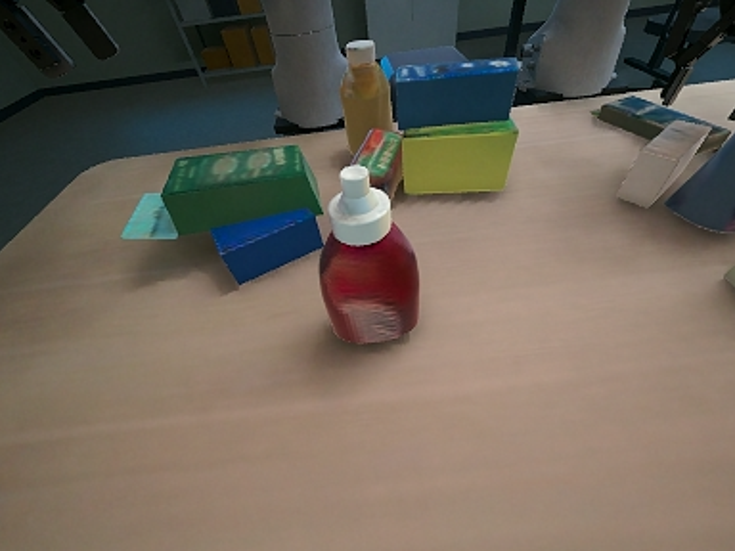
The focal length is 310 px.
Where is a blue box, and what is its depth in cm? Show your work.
Position in the image: (265, 238)
Edges: (222, 258), (315, 216)
Span in the image = √((315 − 222)² + (258 − 216)²) = 102 px
Actual span ≈ 10.4 cm
Depth = focal length × actual span ÷ span in the image = 310 × 10.4 ÷ 102 = 31.6 cm
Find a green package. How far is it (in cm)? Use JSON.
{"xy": [192, 198], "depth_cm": 32.3}
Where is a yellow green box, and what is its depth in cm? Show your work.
Position in the image: (489, 152)
Edges: (402, 158), (512, 153)
Span in the image = √((512 − 402)² + (158 − 153)²) = 110 px
Actual span ≈ 13.5 cm
Depth = focal length × actual span ÷ span in the image = 310 × 13.5 ÷ 110 = 38.0 cm
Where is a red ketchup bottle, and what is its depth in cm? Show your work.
Position in the image: (349, 276)
Edges: (321, 291), (419, 275)
Span in the image = √((419 − 321)² + (291 − 275)²) = 99 px
Actual span ≈ 7.5 cm
Depth = focal length × actual span ÷ span in the image = 310 × 7.5 ÷ 99 = 23.5 cm
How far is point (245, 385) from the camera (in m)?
0.271
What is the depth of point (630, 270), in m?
0.317
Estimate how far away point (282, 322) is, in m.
0.312
